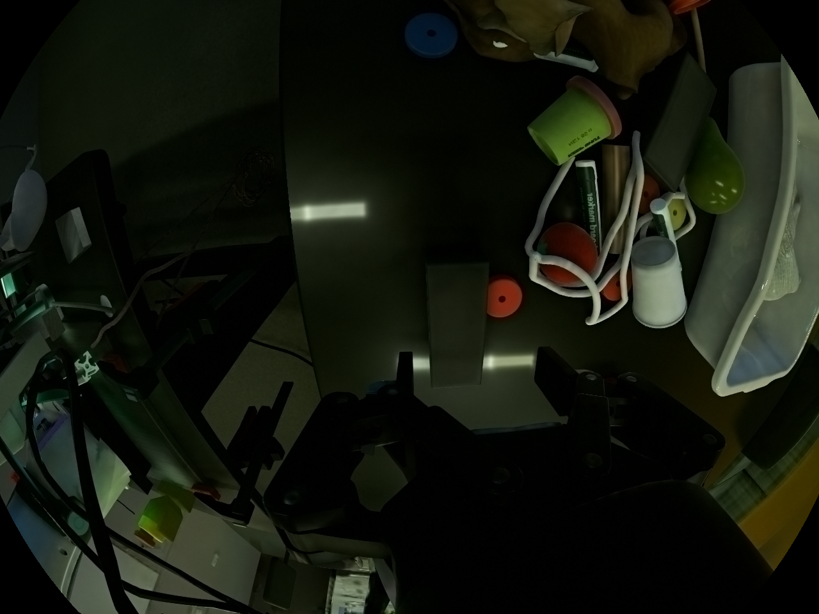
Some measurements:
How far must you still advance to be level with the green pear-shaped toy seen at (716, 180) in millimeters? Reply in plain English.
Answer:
20 mm from the fingertips.
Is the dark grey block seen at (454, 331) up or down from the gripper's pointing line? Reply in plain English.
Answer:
Move down.
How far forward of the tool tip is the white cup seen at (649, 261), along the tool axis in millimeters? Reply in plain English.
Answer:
Approximately 53 mm.
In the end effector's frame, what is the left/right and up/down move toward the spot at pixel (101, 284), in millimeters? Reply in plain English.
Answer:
The gripper should go 310 mm left and 45 mm up.
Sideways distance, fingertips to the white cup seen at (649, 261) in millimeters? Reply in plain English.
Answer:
Should be 162 mm right.
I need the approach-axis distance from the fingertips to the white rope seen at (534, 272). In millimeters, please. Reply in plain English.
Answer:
Roughly 60 mm ahead of the tips.
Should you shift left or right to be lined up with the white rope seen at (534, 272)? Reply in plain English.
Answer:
Easy: right.
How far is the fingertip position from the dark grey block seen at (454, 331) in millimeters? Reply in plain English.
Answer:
I'd put it at 83 mm.
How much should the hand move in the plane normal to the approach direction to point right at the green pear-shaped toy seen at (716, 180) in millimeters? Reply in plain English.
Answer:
Shift 214 mm right and 133 mm up.
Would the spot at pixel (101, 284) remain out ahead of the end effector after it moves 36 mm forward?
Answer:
No.
